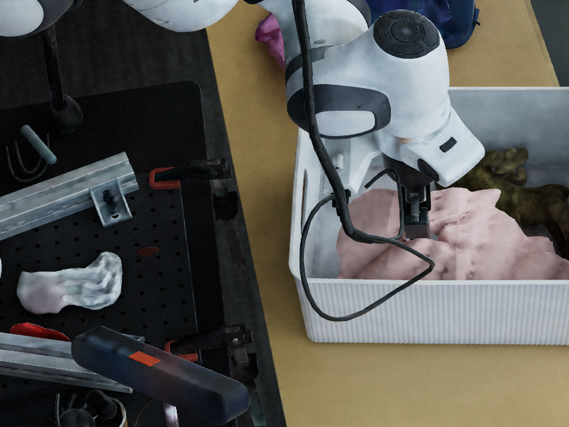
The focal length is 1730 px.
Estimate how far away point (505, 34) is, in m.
2.420
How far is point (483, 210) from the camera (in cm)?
211.2
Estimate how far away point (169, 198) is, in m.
2.268
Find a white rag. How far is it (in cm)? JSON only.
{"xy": [41, 296], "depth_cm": 217.2}
